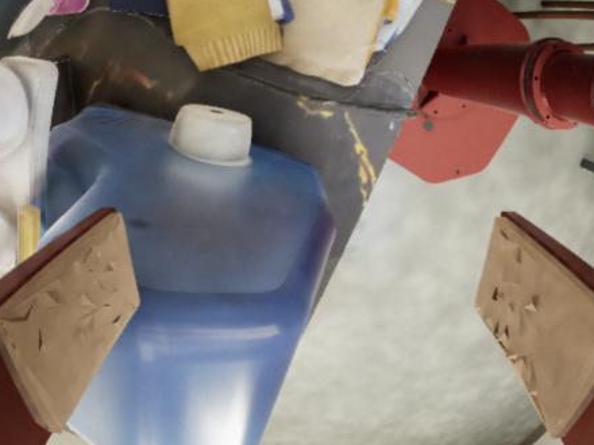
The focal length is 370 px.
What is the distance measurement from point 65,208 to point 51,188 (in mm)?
18

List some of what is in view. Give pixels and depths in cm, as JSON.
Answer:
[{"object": "thin off-white strip", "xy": [26, 18], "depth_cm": 24.2}]

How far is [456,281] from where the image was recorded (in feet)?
4.60

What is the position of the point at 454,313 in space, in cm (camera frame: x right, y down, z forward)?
(69.0, 39.6, 147.2)

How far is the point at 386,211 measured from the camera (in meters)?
1.27

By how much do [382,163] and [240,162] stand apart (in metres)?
0.18

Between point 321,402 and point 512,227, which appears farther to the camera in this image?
point 321,402

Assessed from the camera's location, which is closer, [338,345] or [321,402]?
[338,345]

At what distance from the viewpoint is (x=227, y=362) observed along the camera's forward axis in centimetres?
12.2

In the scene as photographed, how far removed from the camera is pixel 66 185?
221 millimetres

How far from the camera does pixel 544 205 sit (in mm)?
1275

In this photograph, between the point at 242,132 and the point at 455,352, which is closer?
the point at 242,132

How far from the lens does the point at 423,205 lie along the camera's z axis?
126.3 centimetres

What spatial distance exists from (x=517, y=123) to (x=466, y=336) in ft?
3.23

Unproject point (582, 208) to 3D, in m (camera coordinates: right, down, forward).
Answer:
(1.265, -0.078, 1.284)

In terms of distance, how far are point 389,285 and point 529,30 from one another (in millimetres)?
1120

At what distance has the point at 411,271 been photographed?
1.37 m

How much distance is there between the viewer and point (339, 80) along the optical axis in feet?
1.12
